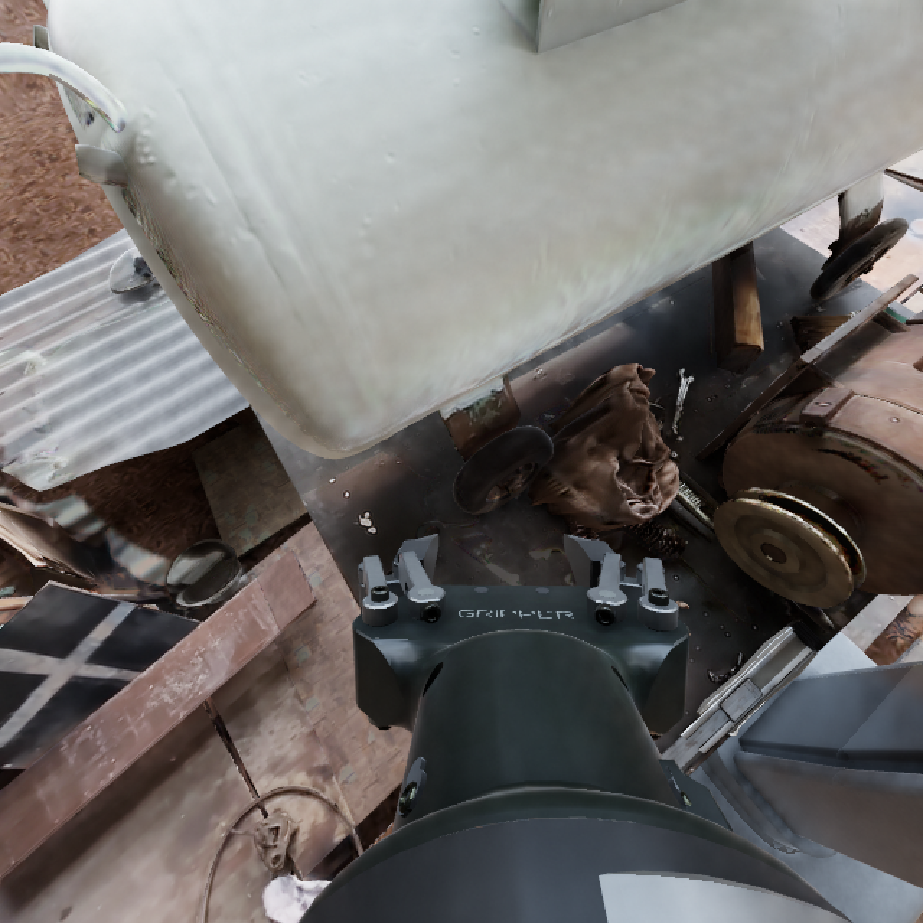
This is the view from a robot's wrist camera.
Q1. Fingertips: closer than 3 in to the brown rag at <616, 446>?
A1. no

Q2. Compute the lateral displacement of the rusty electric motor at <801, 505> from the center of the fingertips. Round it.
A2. 9 in to the right

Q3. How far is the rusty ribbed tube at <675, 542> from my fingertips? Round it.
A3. 10 in

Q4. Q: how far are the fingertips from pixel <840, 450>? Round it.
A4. 10 in

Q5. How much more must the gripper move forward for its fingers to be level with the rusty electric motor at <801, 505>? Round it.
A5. 3 in

